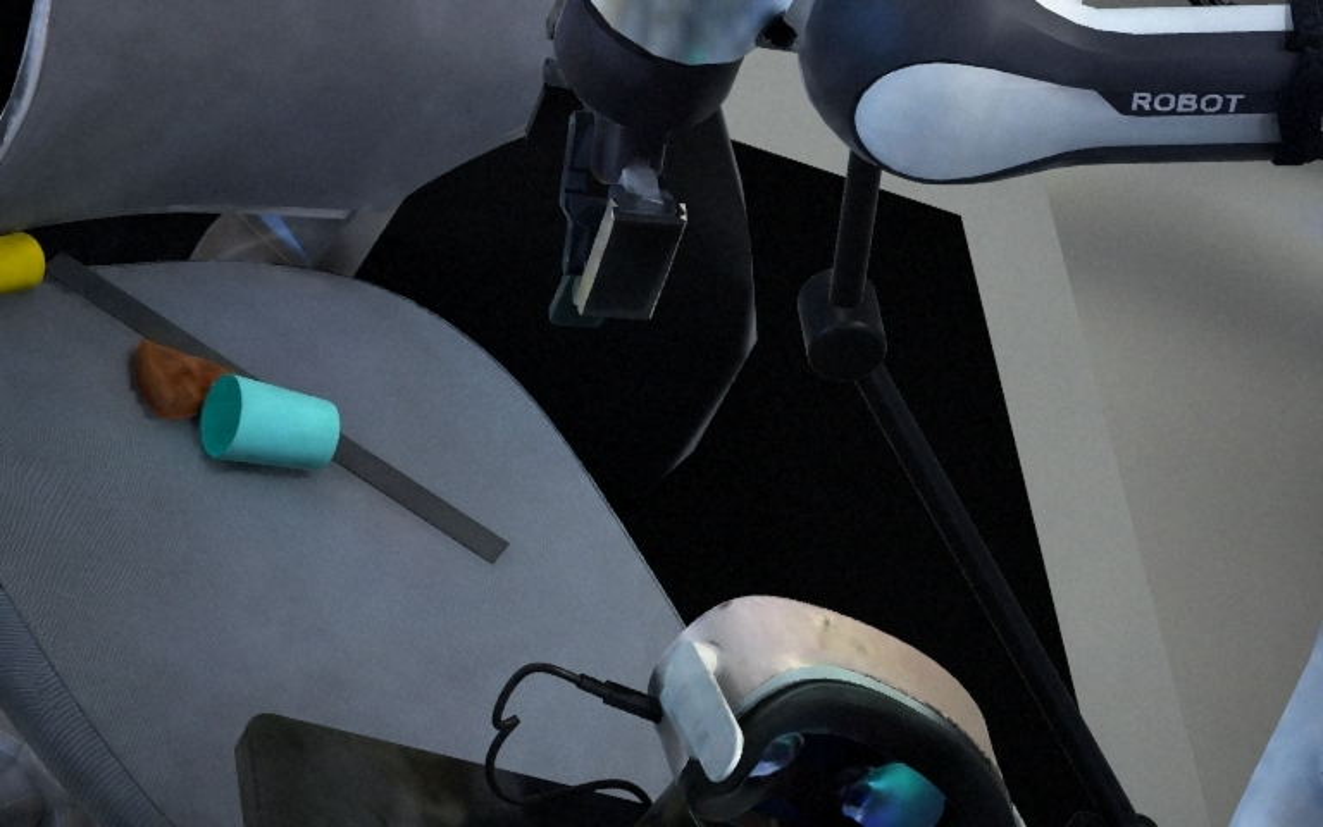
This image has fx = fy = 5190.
The camera's distance to the teal cup at (269,435) comes out to 9.5 feet.
Between the headset at (839,715) and the dark grey strip at (491,545), the object deeper in the scene is the dark grey strip.
The real-world distance between the teal cup at (269,435) and the headset at (839,715) is approximately 2.1 feet.
